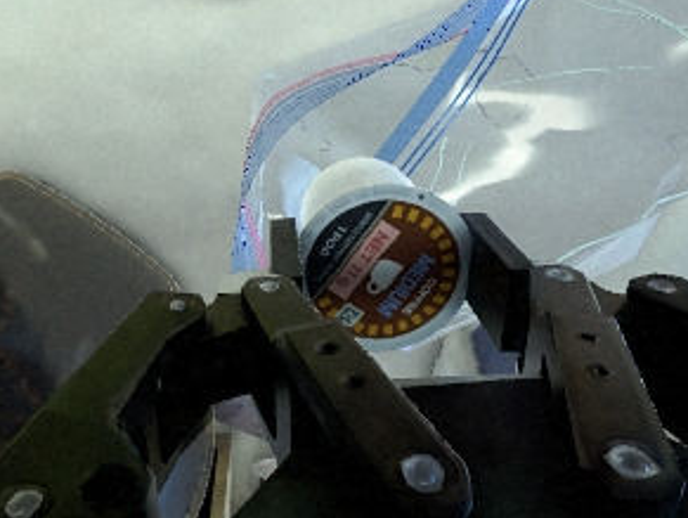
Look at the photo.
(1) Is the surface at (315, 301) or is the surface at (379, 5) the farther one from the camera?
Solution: surface at (379, 5)
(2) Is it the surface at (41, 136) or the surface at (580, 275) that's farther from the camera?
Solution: surface at (41, 136)
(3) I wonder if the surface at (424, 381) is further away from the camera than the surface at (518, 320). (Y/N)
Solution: N
